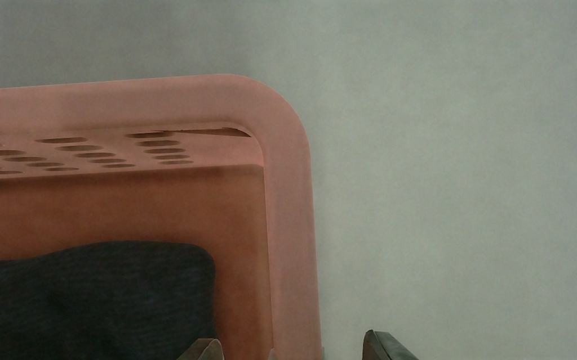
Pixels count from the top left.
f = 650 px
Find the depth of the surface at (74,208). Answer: Maybe 0.211 metres.
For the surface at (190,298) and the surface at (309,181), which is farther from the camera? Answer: It's the surface at (190,298).
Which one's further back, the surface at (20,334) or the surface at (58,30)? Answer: The surface at (58,30) lies farther out.
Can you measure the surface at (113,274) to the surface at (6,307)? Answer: Roughly 0.027 metres.
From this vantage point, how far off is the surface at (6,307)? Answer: 0.164 metres.
